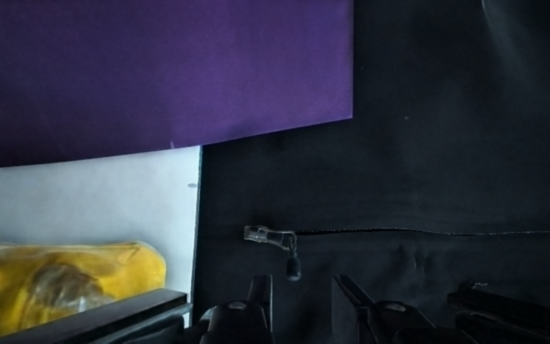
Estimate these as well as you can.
**If the gripper were to line up with the surface at <185, 113>, would it shift left or right?
A. left
B. right**
A

**If the gripper were to line up with the surface at <317, 39>, would it shift left or right?
A. left
B. right**
B

**If the gripper were to line up with the surface at <46, 144>, would it shift left or right?
A. right
B. left**
B

